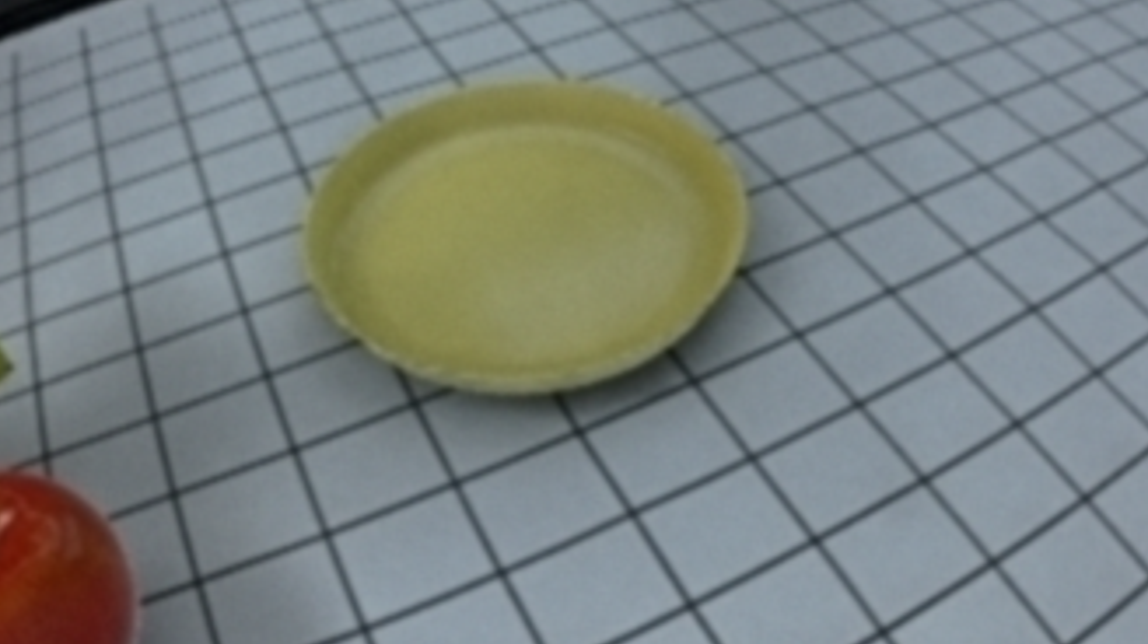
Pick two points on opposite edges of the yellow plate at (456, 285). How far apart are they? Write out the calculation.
True size ≈ 18.4 cm
Opposite edges: (301, 236), (745, 236)
Apparent size = 745 - 301 = 444 px
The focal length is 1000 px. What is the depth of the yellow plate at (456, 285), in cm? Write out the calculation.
Distance = focal length · true size / apparent size = 1000 · 18.4 / 444 = 41.4 cm
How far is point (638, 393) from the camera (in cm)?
36.3
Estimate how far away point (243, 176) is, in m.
0.48
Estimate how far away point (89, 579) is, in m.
0.25
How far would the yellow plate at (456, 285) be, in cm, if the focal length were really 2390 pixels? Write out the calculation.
Distance = focal length · true size / apparent size = 2390 · 18.4 / 444 = 99.0 cm
